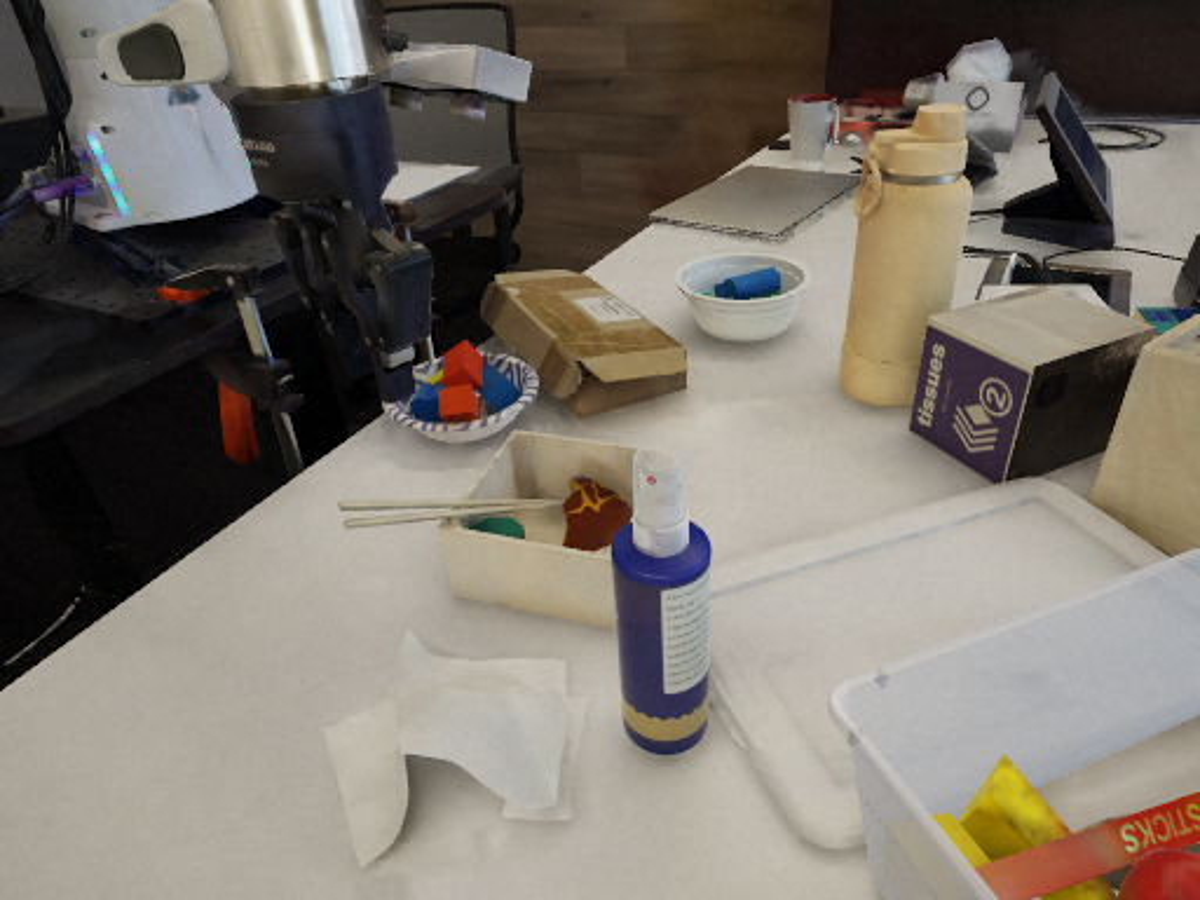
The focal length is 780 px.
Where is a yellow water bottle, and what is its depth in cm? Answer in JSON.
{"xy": [926, 270], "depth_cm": 67.3}
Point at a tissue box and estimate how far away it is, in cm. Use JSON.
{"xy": [978, 408], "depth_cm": 62.9}
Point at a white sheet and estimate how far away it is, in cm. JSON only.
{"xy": [507, 711], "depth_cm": 44.0}
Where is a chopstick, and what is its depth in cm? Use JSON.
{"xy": [352, 523], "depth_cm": 48.3}
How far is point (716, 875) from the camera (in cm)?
38.9
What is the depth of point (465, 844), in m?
0.411
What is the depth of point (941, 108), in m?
0.643
